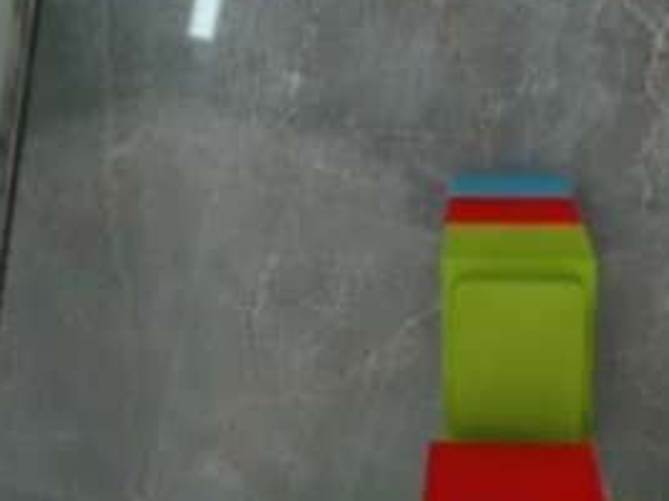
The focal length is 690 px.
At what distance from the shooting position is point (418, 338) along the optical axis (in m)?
0.215

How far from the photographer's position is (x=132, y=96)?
7.98 inches

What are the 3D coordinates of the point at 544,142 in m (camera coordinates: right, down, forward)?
(0.059, -0.030, 0.182)

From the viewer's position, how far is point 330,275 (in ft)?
0.697

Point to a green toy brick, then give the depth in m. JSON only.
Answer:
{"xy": [514, 341], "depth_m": 0.138}

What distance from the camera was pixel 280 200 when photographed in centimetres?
20.6

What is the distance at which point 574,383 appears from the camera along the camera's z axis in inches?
5.48

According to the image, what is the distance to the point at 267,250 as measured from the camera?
21.3cm

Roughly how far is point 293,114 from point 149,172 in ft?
0.152

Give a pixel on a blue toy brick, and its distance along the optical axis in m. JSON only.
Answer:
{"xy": [474, 185], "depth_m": 0.180}

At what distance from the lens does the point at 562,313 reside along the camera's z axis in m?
0.134

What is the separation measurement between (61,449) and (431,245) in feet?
0.464

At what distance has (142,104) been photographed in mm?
203

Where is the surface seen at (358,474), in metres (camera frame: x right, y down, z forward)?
(0.010, 0.070, 0.239)

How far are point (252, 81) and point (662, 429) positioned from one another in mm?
161
